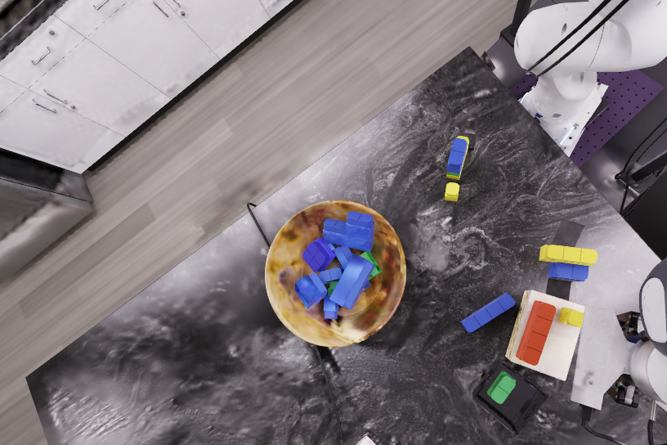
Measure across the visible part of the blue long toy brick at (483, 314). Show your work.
Physical span ~ 12.4 cm
Edges: (464, 327), (511, 297)
Apparent span = sqrt((511 - 464)**2 + (327 - 297)**2) = 56 px
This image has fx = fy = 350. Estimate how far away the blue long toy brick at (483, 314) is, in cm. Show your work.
Distance = focal length * physical span / apparent span = 350 * 12.4 / 56 = 77.5 cm
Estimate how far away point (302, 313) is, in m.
0.88
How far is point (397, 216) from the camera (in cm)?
89.8
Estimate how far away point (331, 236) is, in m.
0.88
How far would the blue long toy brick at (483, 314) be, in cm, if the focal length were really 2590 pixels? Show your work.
Distance = focal length * physical span / apparent span = 2590 * 12.4 / 56 = 573.5 cm
